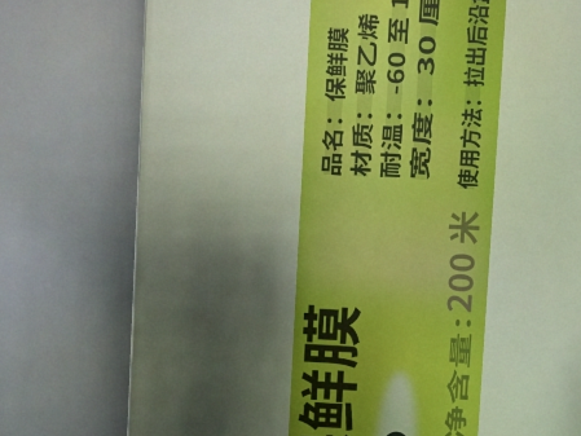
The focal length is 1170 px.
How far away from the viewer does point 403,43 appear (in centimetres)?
15.9

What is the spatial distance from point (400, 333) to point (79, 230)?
0.061m

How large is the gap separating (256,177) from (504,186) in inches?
1.33

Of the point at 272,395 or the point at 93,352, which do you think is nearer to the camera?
the point at 272,395

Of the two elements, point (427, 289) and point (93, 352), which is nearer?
point (427, 289)

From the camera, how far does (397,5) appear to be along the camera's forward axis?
15.8cm

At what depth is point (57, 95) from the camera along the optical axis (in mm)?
191

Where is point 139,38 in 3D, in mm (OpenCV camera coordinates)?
(-25, -29, 190)

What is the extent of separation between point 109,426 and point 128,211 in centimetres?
3.7

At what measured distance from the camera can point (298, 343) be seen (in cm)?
16.3

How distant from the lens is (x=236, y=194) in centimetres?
16.1

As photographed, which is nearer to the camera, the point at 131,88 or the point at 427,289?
the point at 427,289

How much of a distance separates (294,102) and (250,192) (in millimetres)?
14

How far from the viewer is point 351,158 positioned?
16.0 centimetres

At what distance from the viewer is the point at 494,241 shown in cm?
16.1

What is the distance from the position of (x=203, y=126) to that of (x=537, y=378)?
0.058 meters

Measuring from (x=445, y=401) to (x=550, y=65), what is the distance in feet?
0.158

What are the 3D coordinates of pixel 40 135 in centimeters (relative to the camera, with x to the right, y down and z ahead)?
(-4.1, -1.4, 19.2)

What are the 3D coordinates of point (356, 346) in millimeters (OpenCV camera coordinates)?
(9, 18, 163)

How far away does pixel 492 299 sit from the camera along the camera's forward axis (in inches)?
6.39

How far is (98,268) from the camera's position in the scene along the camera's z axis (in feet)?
0.638
